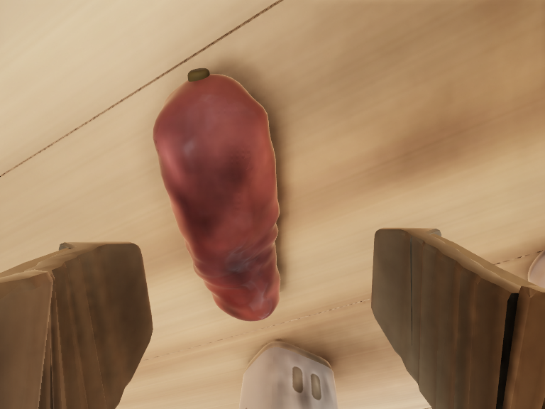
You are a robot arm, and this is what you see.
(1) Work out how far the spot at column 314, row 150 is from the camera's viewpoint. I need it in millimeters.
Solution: 132 mm, roughly.
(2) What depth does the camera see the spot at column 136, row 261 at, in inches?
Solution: Somewhere near 3.0 in.
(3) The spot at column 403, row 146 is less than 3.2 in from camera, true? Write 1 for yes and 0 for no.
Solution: 0
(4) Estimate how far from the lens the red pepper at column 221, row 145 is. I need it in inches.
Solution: Around 3.9 in.
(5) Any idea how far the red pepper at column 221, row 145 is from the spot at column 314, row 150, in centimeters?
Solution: That's roughly 4.8 cm.
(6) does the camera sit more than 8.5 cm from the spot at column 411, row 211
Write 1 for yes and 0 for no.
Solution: 1
